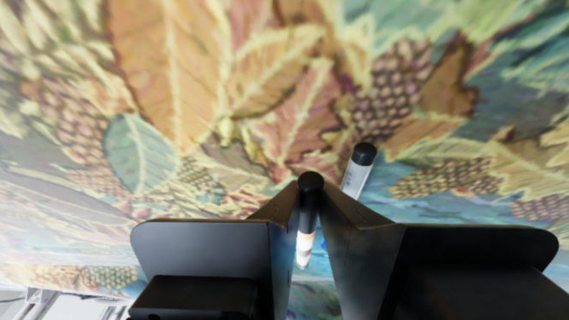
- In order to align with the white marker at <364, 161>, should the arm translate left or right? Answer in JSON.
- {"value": "right"}
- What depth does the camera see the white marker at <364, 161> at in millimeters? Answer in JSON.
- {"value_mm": 111}
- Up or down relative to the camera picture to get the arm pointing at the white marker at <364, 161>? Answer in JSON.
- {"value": "up"}
